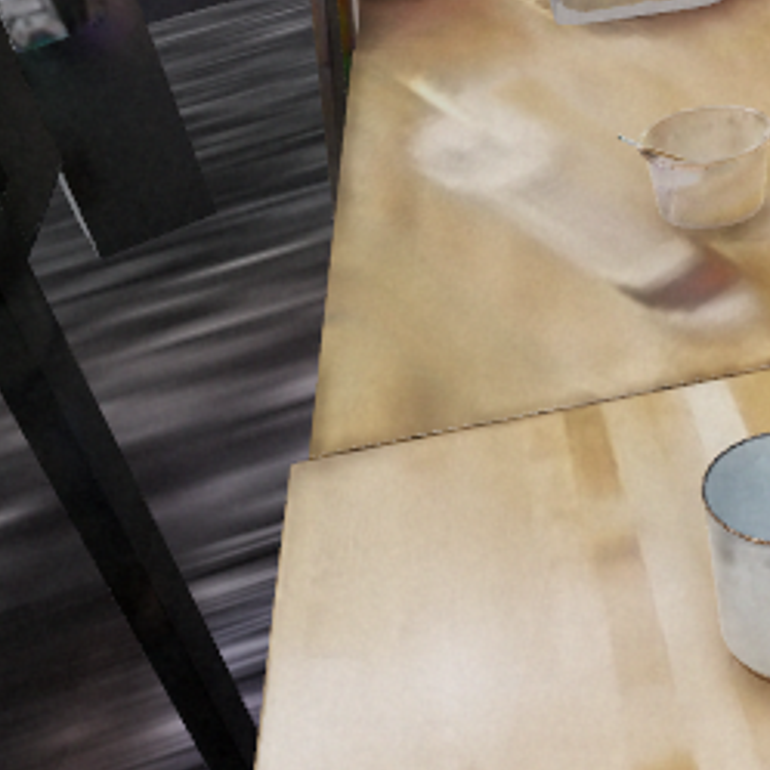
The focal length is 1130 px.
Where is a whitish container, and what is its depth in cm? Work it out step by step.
Location: (728, 143)
Edges: (647, 166), (766, 166)
Apparent size = 766 - 647 = 119 px
True size ≈ 8.8 cm
Distance from the camera = focal length × true size / apparent size = 1130 × 8.8 / 119 = 83.6 cm
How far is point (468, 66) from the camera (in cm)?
124.5
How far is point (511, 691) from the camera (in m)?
0.54
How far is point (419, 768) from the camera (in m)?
0.52
